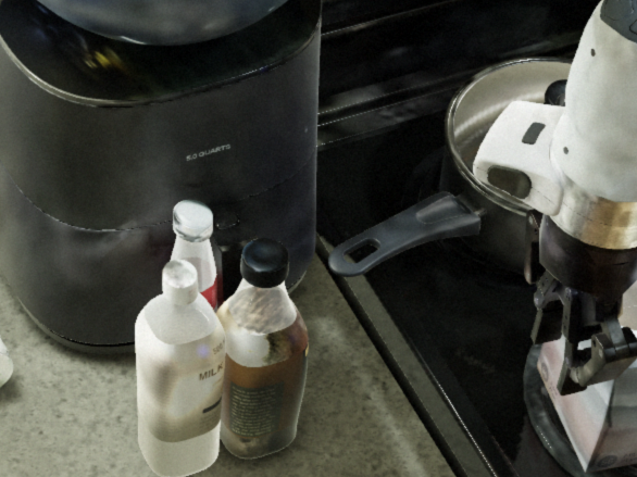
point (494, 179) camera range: 4 ft
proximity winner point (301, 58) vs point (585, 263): point (585, 263)
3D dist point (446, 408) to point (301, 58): 1 ft
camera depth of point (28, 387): 6 ft
